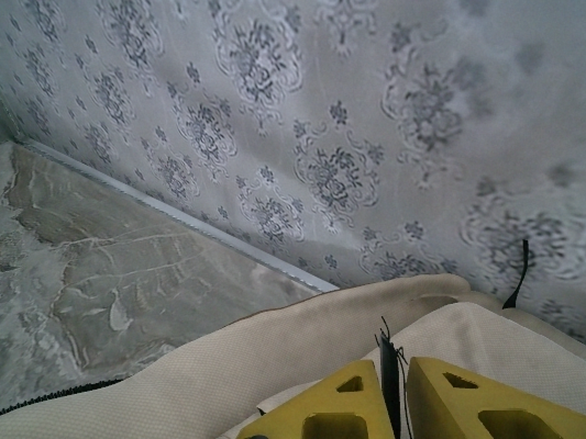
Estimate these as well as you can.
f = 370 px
Camera-to-spot at [234, 431] range?
A. 42.1cm
B. 6.0cm
C. 11.5cm
D. 22.0cm
Answer: C.
Report the depth value at the spot at [496, 65].
A. 15.5cm
B. 26.8cm
Answer: A.
The spot at [2, 217] further away than the spot at [420, 43]?
A. No
B. Yes
Answer: B.
